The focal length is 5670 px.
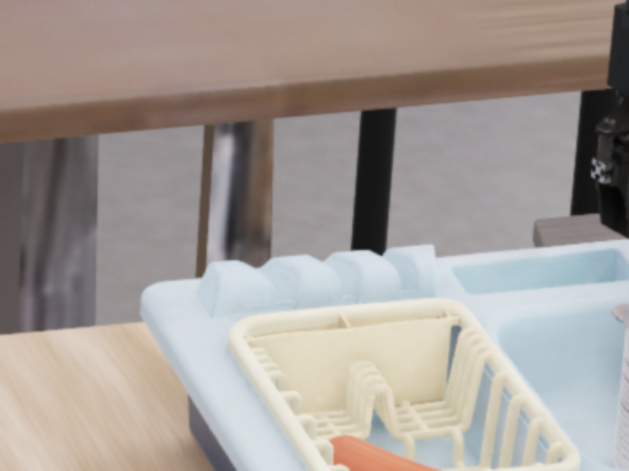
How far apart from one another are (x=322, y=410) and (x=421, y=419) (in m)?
0.050

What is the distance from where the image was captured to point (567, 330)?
288.7 cm

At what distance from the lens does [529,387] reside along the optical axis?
2.799m

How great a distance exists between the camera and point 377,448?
9.090ft

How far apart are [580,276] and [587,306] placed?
0.059 m

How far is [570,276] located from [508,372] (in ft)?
0.522

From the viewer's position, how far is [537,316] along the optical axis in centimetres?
288.0

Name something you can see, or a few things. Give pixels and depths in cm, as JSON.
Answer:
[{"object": "yellow dish rack", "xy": [322, 391], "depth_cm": 282.9}]

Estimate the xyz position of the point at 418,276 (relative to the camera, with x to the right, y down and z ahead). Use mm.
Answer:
(53, 21, 2875)

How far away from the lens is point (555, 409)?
289.2 cm

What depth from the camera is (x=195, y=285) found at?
287.8 cm

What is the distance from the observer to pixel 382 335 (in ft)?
9.308

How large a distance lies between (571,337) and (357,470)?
17.8cm

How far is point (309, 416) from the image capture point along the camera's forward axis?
2.741 m

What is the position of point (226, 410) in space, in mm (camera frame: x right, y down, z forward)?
(-43, 85, 2757)
